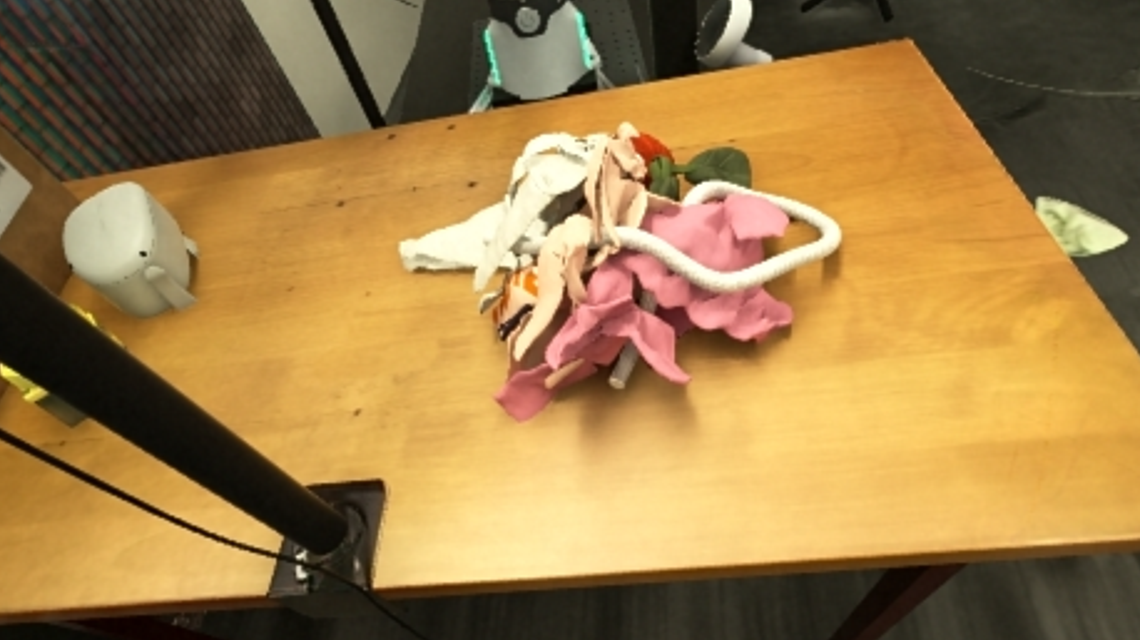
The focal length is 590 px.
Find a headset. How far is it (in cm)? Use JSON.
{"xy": [150, 255], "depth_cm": 59.0}
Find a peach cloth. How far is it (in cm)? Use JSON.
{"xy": [551, 275], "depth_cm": 41.8}
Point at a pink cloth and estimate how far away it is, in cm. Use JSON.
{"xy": [603, 315], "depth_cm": 38.7}
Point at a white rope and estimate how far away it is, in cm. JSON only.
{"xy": [713, 277], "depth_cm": 42.0}
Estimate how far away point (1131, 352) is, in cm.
41.4
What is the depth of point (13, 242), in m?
0.628
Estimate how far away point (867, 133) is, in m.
0.598
